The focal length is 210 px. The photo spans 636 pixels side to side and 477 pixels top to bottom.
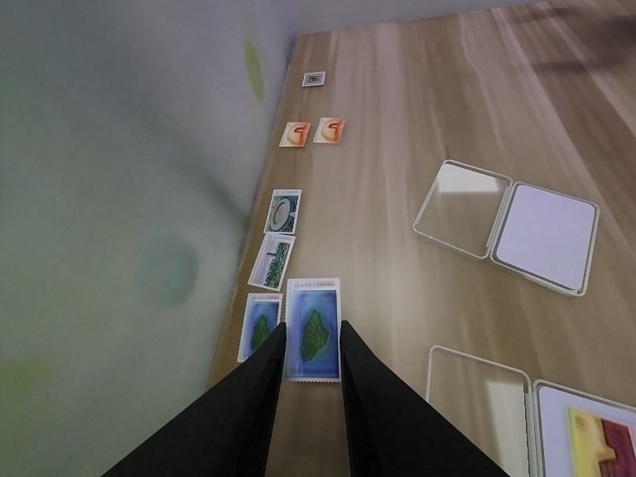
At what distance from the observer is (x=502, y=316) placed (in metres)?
0.146

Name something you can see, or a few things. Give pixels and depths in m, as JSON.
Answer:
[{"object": "grey arena stamp", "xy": [281, 224], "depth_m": 0.201}, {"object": "clear plastic stamp case", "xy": [465, 197], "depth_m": 0.185}]

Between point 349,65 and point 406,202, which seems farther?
point 349,65

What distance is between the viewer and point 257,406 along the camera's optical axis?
6.2 cm

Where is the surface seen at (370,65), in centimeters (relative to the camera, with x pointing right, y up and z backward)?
(7.2, 23.6, -28.7)

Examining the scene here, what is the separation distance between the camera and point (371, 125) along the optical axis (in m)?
0.240

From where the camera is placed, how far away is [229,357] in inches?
6.31

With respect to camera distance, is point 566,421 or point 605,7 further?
point 605,7

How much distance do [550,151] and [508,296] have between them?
15.2cm

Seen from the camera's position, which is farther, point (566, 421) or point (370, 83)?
point (370, 83)

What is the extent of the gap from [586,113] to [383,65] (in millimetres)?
220

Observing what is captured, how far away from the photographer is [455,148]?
21.0 cm

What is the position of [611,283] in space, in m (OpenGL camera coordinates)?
(0.203, -0.031, -0.145)

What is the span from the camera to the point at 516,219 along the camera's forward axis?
167mm

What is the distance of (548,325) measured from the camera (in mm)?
140

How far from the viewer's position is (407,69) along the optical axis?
0.272m

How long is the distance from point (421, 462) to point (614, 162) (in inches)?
11.62

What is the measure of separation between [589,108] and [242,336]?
0.389 meters
